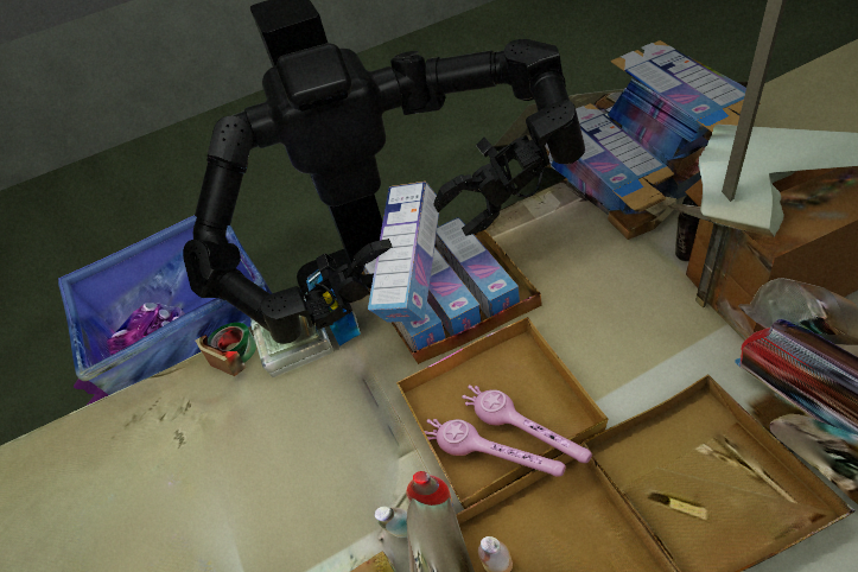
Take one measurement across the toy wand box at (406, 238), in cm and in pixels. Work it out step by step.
Physical size: about 33.3 cm
Edge pixels: (395, 321), (414, 182)
Size in pixels = sqrt((414 - 395)^2 + (321 - 182)^2) = 140 px
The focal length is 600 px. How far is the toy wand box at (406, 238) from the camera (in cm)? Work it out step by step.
Distance from the camera = focal length * physical size / size in pixels = 600 * 33.3 / 140 = 142.7 cm
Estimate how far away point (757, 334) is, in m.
1.294
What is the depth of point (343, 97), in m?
1.396
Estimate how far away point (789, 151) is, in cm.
130.4
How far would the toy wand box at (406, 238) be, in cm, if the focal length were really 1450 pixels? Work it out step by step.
Distance from the camera = focal length * physical size / size in pixels = 1450 * 33.3 / 140 = 344.9 cm
